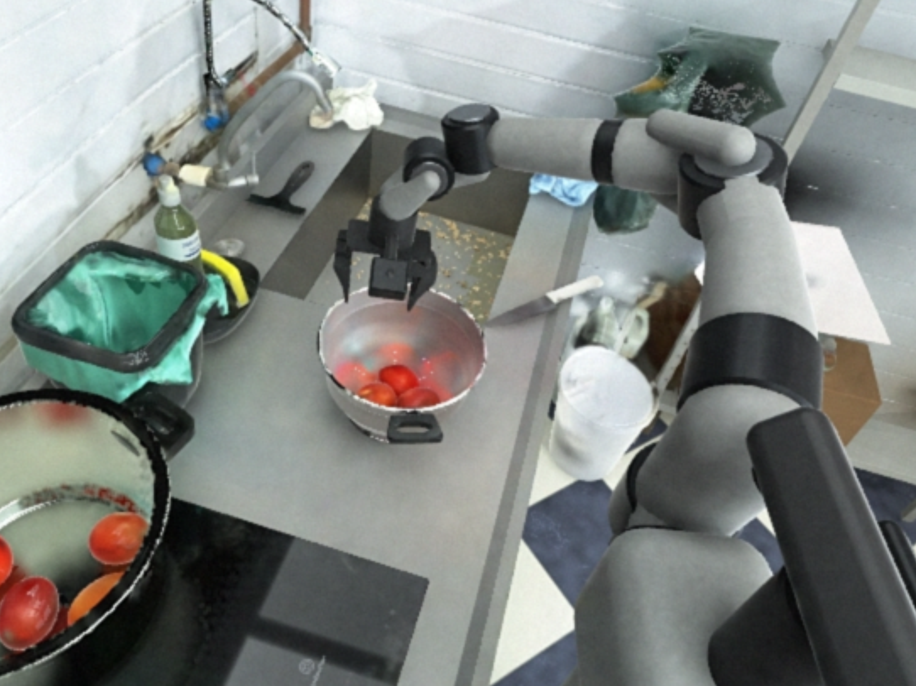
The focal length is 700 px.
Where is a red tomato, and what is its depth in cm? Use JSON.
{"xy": [21, 604], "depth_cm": 74.6}
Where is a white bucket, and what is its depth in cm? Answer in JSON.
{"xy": [590, 381], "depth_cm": 193.7}
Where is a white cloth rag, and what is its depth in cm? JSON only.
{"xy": [364, 108], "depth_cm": 160.9}
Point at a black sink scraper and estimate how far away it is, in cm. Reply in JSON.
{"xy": [271, 201], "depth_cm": 136.6}
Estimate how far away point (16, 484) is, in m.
0.845
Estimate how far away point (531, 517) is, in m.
1.980
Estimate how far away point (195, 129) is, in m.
1.373
